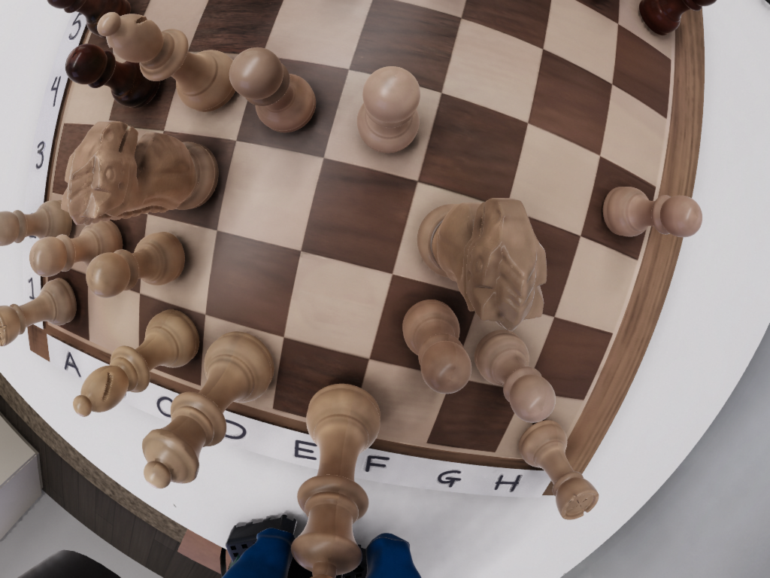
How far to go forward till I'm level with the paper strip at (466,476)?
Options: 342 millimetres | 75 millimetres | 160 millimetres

75 millimetres

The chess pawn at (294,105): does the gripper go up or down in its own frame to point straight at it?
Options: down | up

up

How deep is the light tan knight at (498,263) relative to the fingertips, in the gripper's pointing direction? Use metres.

0.013 metres.

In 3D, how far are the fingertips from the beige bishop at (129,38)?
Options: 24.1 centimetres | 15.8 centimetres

15.8 centimetres

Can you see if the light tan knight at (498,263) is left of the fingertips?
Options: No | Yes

No

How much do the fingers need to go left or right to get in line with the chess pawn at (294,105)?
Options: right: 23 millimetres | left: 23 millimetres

left: 23 millimetres

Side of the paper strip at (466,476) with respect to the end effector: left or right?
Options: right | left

right

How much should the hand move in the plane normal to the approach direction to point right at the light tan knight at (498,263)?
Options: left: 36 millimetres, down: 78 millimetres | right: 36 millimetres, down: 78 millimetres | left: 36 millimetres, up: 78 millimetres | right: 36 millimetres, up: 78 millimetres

right: 36 millimetres, up: 78 millimetres

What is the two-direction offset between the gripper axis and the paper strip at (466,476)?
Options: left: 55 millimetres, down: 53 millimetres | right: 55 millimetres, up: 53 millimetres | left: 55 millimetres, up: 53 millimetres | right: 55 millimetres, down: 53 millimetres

right: 55 millimetres, down: 53 millimetres

